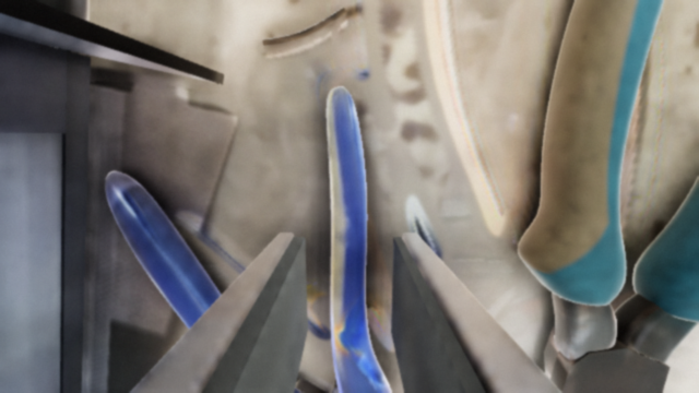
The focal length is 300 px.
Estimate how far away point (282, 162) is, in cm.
9.0
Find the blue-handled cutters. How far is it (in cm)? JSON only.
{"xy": [352, 349], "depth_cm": 8.7}
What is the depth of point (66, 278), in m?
0.086
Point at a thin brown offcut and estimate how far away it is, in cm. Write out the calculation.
Pixel: (279, 40)
Edges: (266, 45), (346, 13)
Size in pixels = √((346 - 266)² + (45 - 13)²) = 86 px
Physical size ≈ 2.3 cm
Depth = focal length · physical size / size in pixels = 300 · 2.3 / 86 = 8.0 cm
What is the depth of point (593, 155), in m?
0.063
